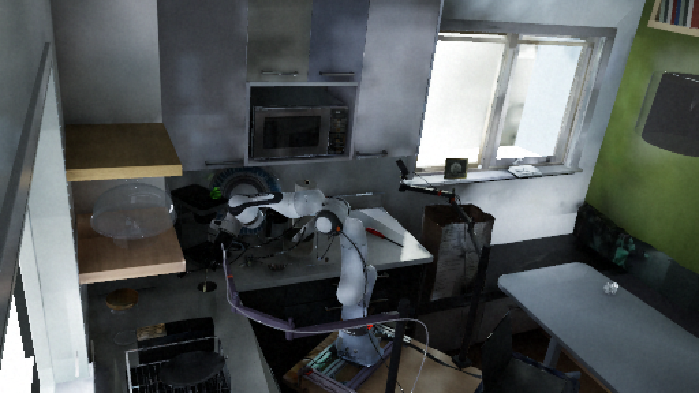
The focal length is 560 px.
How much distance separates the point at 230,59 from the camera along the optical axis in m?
2.495

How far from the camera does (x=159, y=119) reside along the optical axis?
2.054m

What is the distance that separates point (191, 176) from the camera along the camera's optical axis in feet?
9.997

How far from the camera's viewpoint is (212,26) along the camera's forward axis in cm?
240.5

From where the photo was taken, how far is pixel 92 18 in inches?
71.96

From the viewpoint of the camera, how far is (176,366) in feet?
6.541

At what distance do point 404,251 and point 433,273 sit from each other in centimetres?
38.8

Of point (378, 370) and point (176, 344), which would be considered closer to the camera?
point (176, 344)

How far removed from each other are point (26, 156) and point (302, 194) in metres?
1.576

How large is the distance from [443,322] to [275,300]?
4.367ft

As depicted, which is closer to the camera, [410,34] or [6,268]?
[6,268]

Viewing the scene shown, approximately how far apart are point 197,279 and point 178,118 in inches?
30.58

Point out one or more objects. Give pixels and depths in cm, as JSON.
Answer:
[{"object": "clear dome cover", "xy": [149, 206], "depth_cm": 182.5}, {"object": "cabinet door", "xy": [273, 59], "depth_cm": 257.4}, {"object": "microwave", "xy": [302, 123], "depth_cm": 278.0}, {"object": "dark oval disc", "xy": [202, 363], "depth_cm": 200.3}]

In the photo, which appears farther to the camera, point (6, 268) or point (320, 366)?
point (320, 366)

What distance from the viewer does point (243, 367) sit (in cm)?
219.3

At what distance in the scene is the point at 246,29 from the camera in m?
2.469

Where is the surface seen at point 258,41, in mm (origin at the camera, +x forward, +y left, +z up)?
(2512, 408, 696)

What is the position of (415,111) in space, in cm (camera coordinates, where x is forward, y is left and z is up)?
(301.7, -35.7, 46.0)
